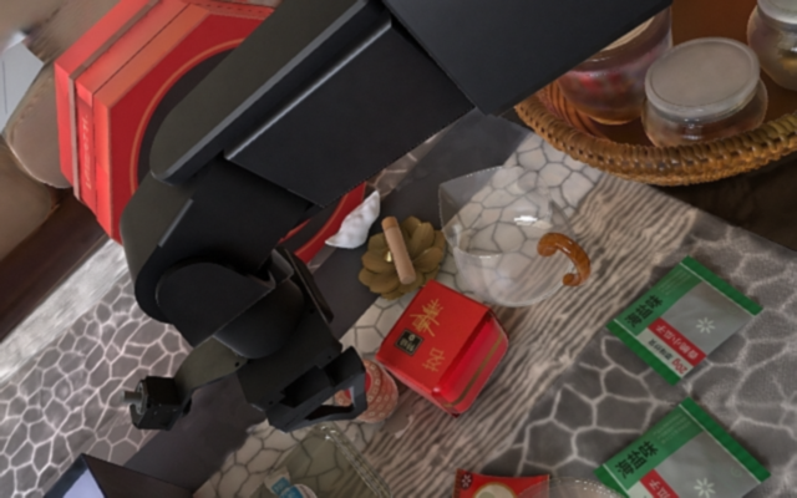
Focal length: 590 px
Find the distance between the clear glass pitcher at pixel (537, 240) and the red octagonal gift box at pixel (153, 24). I need it in inches. A rough figure will do. Say it as you would aloud.
fourteen inches
How wide should I open the fingers to get around the small red box at pixel (463, 341)? I need it in inches. A rough figure will do. Say it as you would aloud.
three inches
Out of the red octagonal gift box at pixel (153, 24) and the green seed packet at pixel (697, 323), which one is the farther away?
the red octagonal gift box
Estimate the distance that separates the small red box at pixel (463, 341) and the green seed packet at pixel (697, 323). I need it in inches. A rough figure will do. Say it as you would aloud.
seven inches
the clear glass pitcher at pixel (537, 240), width
I need it in inches. A rough figure will do. Say it as you would aloud.
four inches
To grasp the green seed packet at pixel (697, 323), what opening width is needed? I need it in inches. A rough figure will do. Say it as you would aloud.
three inches
